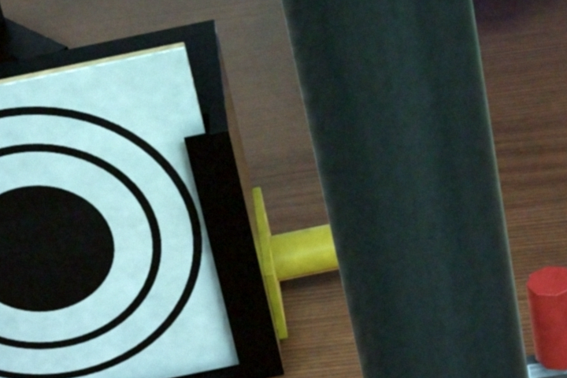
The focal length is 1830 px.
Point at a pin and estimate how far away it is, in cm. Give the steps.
Pixel: (566, 322)
Edge pixels: (549, 266), (562, 370)
Span in pixels = √((562 - 549)² + (370 - 266)²) = 105 px
Real span ≈ 2.7 cm
Depth = focal length · real span / span in pixels = 1830 · 2.7 / 105 = 47.1 cm
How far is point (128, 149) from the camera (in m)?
0.565
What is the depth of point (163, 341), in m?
0.603
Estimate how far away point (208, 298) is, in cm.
59.6
